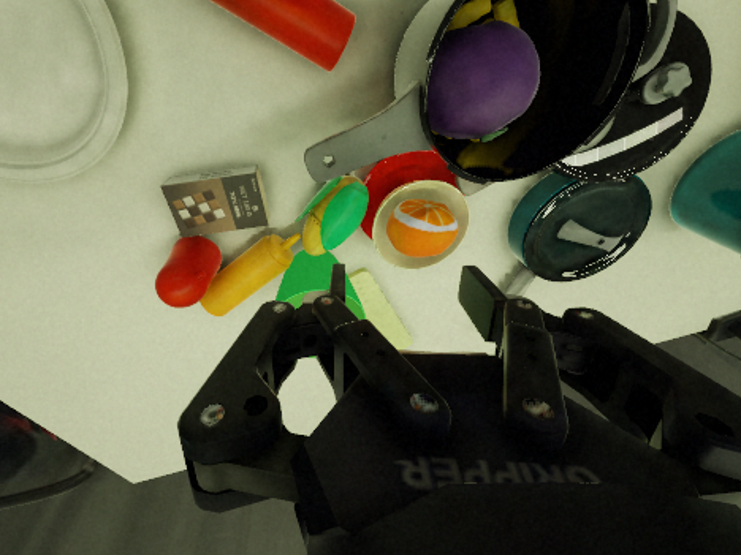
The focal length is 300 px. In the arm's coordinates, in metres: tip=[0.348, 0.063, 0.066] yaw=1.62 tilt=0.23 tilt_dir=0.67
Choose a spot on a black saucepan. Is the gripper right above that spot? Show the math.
Black saucepan: at (581, 26)
Where the gripper would land: (362, 197)
Offset right in the image ~ 0.121 m
Offset up in the image ~ 0.118 m
Image right, in the arm's axes = (cos(yaw), sin(yaw)) = (cos(1.62), sin(1.62)) = (-0.049, 0.999)
Image up, in the arm's axes = (-sin(yaw), cos(yaw)) = (-0.999, -0.049)
Move = offset right * image right + offset up * image up = 0.121 * (-0.049, 0.999) + 0.118 * (-0.999, -0.049) = (-0.124, 0.115) m
Target = tip + move = (0.348, 0.063) + (-0.124, 0.115) = (0.224, 0.178) m
Length of the move = sqrt((-0.124)**2 + 0.115**2) = 0.169 m
Lined up (within 0.02 m)? 0.169 >= 0.02, so no
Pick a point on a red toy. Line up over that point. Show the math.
Red toy: at (205, 261)
Where the gripper would land: (362, 197)
Offset right in the image ~ -0.138 m
Offset up in the image ~ -0.042 m
Image right, in the arm's axes = (cos(yaw), sin(yaw)) = (cos(1.62), sin(1.62)) = (-0.049, 0.999)
Image up, in the arm's axes = (-sin(yaw), cos(yaw)) = (-0.999, -0.049)
Move = offset right * image right + offset up * image up = -0.138 * (-0.049, 0.999) + (-0.042) * (-0.999, -0.049) = (0.049, -0.136) m
Target = tip + move = (0.348, 0.063) + (0.049, -0.136) = (0.397, -0.073) m
Length of the move = sqrt(0.049**2 + (-0.136)**2) = 0.145 m
Lined up already (within 0.02 m)? 0.145 >= 0.02, so no
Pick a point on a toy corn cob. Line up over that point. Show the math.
Toy corn cob: at (320, 230)
Where the gripper would land: (362, 197)
Offset right in the image ~ -0.039 m
Offset up in the image ~ -0.012 m
Image right, in the arm's axes = (cos(yaw), sin(yaw)) = (cos(1.62), sin(1.62)) = (-0.049, 0.999)
Image up, in the arm's axes = (-sin(yaw), cos(yaw)) = (-0.999, -0.049)
Move = offset right * image right + offset up * image up = -0.039 * (-0.049, 0.999) + (-0.012) * (-0.999, -0.049) = (0.014, -0.038) m
Target = tip + move = (0.348, 0.063) + (0.014, -0.038) = (0.362, 0.025) m
Length of the move = sqrt(0.014**2 + (-0.038)**2) = 0.040 m
Lined up already (within 0.02 m)? 0.040 >= 0.02, so no
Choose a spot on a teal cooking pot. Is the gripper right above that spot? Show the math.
Teal cooking pot: at (738, 192)
Where the gripper would land: (362, 197)
Offset right in the image ~ 0.308 m
Offset up in the image ~ 0.004 m
Image right, in the arm's axes = (cos(yaw), sin(yaw)) = (cos(1.62), sin(1.62)) = (-0.049, 0.999)
Image up, in the arm's axes = (-sin(yaw), cos(yaw)) = (-0.999, -0.049)
Move = offset right * image right + offset up * image up = 0.308 * (-0.049, 0.999) + 0.004 * (-0.999, -0.049) = (-0.019, 0.307) m
Target = tip + move = (0.348, 0.063) + (-0.019, 0.307) = (0.329, 0.370) m
Length of the move = sqrt((-0.019)**2 + 0.307**2) = 0.308 m
Lined up (within 0.02 m)? 0.308 >= 0.02, so no
